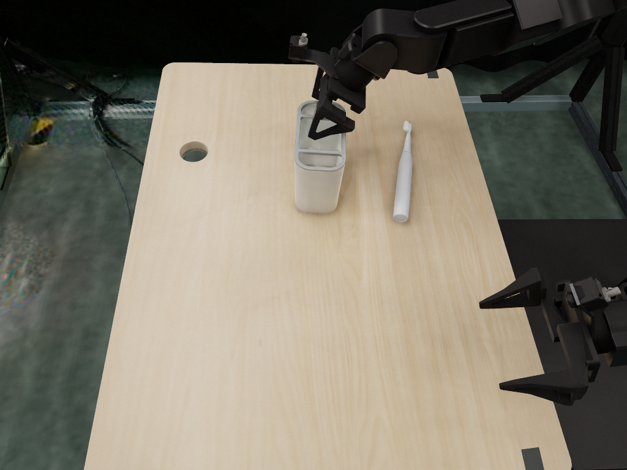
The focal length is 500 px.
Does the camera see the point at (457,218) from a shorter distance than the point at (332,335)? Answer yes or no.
No.
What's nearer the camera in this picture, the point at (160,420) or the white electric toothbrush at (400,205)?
point at (160,420)
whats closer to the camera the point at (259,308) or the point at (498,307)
point at (498,307)
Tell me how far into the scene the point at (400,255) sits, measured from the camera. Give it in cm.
79.1
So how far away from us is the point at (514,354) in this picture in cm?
70.7
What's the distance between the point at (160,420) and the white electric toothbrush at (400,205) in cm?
47.5
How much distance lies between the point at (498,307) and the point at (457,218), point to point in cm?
24.3
